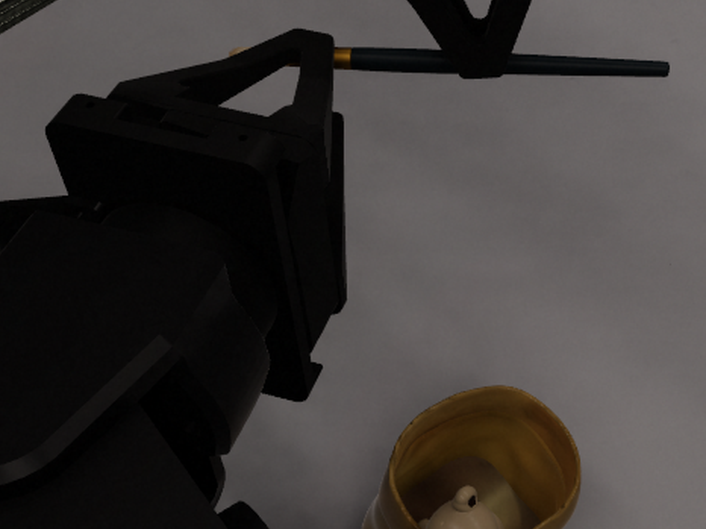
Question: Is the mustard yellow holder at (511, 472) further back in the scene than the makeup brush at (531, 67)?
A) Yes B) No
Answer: A

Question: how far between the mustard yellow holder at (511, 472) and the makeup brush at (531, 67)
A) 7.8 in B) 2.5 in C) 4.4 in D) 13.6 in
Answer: A

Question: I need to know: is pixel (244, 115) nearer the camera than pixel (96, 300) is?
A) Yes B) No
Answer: B

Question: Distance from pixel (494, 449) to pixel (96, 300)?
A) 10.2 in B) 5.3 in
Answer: A

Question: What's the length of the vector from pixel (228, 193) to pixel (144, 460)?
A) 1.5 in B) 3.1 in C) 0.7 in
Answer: B

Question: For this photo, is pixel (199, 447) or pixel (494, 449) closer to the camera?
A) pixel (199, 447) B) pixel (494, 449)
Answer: A

